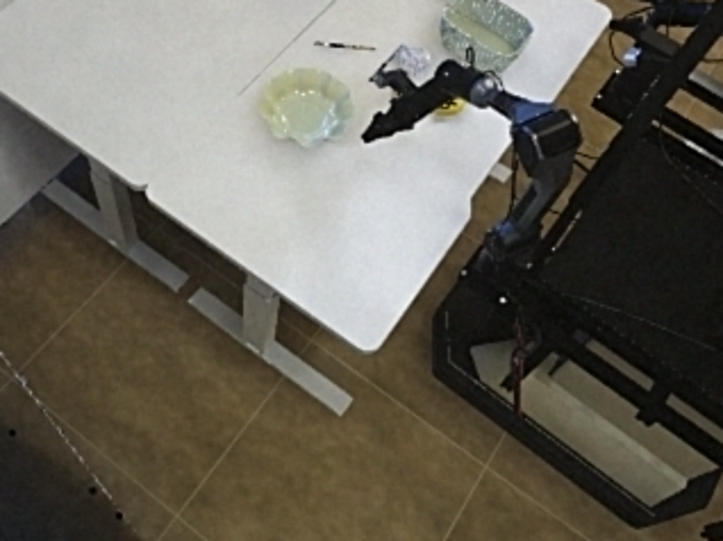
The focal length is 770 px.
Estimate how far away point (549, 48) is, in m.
1.97
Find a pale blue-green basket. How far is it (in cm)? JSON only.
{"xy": [469, 28], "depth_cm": 197.7}
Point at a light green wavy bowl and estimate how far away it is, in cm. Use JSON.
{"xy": [317, 107], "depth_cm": 180.0}
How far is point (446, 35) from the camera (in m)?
1.89
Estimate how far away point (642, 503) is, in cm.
200.7
